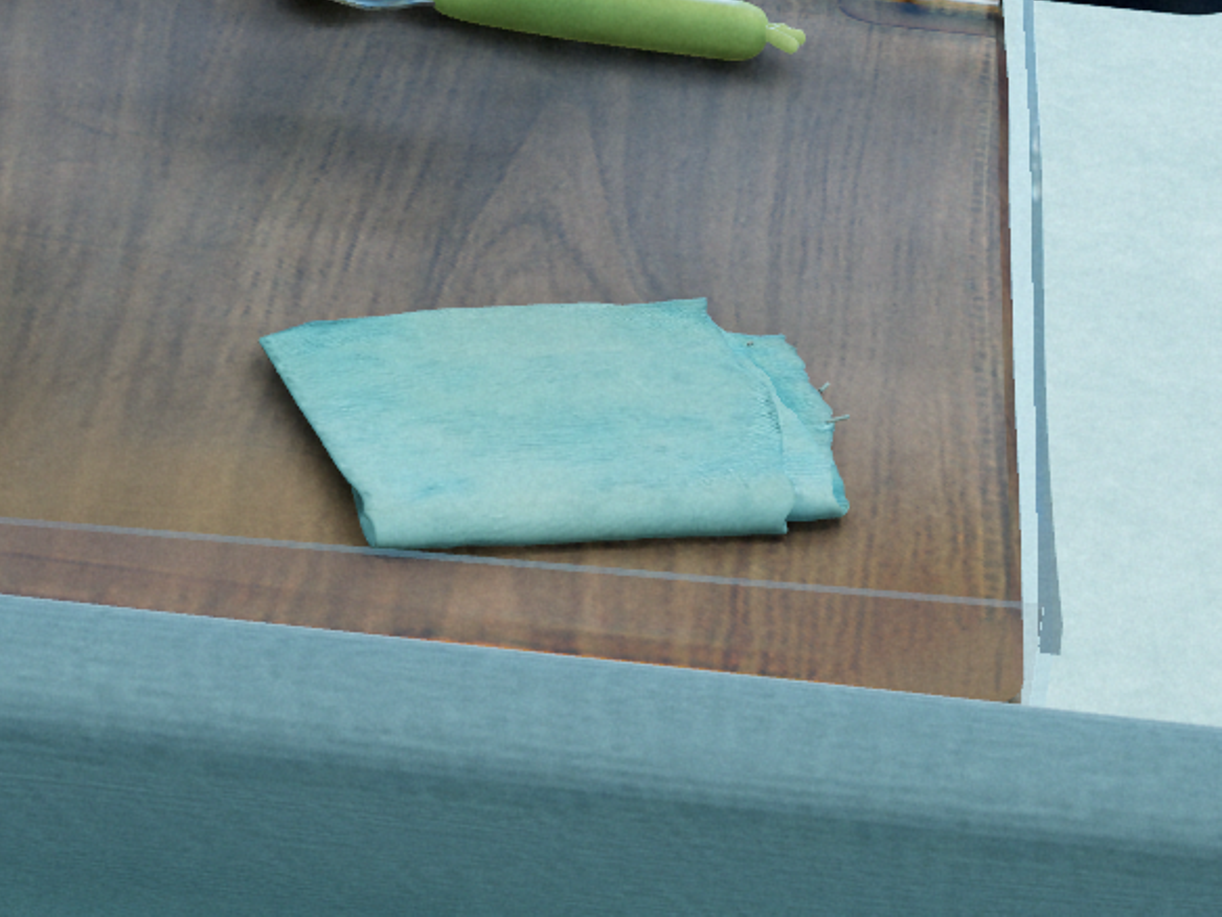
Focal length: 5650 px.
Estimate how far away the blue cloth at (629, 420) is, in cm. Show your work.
Real size ≈ 12.9 cm
Opposite edges: (316, 434), (832, 411)
Apparent size = √((832 - 316)² + (434 - 411)²) = 517 px
Distance from the camera = focal length · real size / apparent size = 5650 · 12.9 / 517 = 141.0 cm
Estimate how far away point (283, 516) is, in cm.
129.3
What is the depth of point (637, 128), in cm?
149.4
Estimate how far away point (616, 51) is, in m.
1.538
